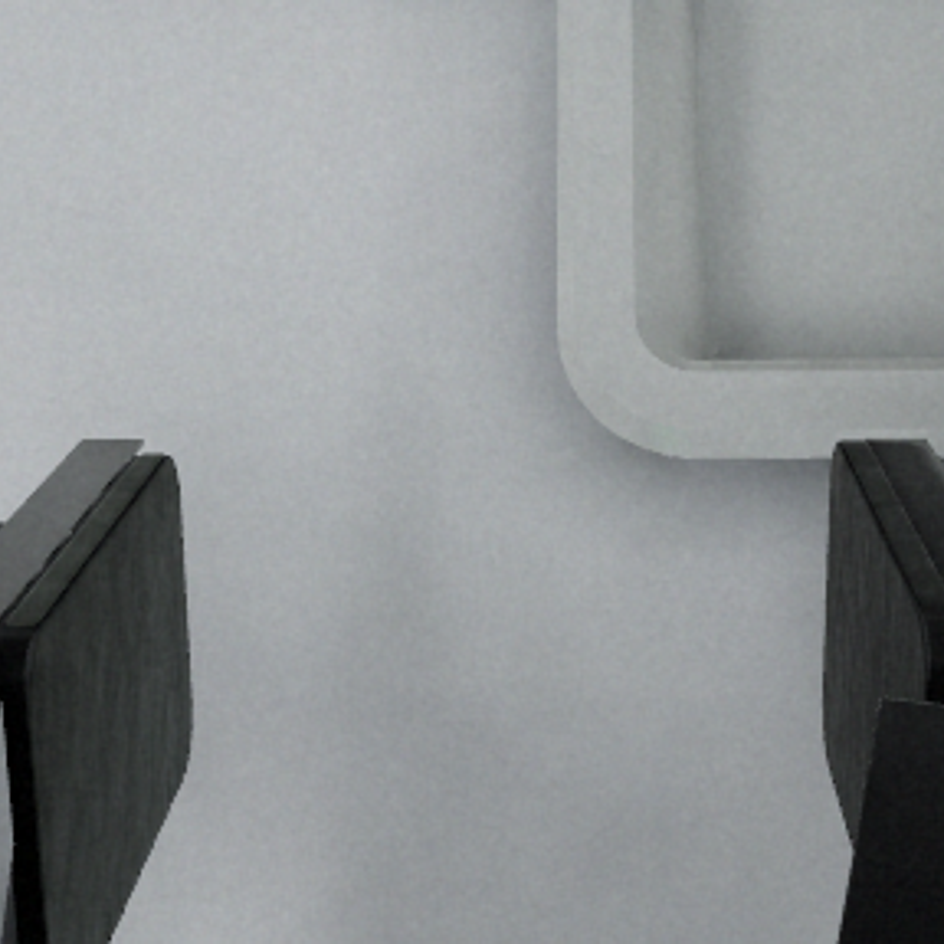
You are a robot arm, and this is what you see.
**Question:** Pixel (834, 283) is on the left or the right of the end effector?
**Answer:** right

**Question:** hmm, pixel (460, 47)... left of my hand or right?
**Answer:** left

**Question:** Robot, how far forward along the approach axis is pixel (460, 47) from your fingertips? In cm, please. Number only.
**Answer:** 14.9

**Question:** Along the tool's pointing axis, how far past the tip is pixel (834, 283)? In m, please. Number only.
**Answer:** 0.124

